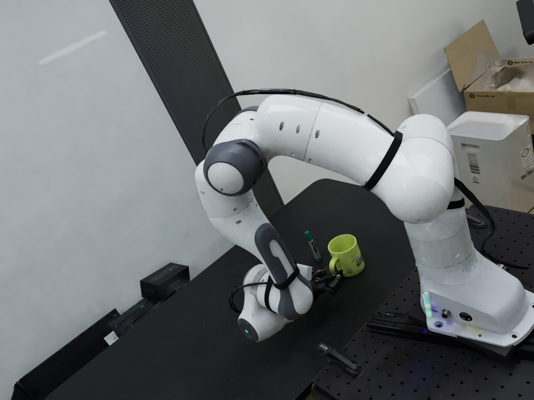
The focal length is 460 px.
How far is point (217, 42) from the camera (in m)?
1.98
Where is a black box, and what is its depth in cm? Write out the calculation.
Pixel: (160, 286)
Edge pixels: (141, 295), (188, 267)
Span in pixels = √((188 − 141)² + (295 − 267)²) = 55 px
True span ≈ 23.0 cm
Depth = focal length × true span / span in pixels = 460 × 23.0 / 55 = 192.4 cm
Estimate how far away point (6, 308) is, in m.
1.75
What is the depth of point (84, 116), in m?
1.75
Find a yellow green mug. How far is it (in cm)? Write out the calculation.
Pixel: (347, 246)
Edge pixels: (336, 236), (350, 276)
Span in pixels = √((350 − 336)² + (276 − 236)²) = 42 px
True span ≈ 12.5 cm
Depth = focal length × true span / span in pixels = 460 × 12.5 / 42 = 136.9 cm
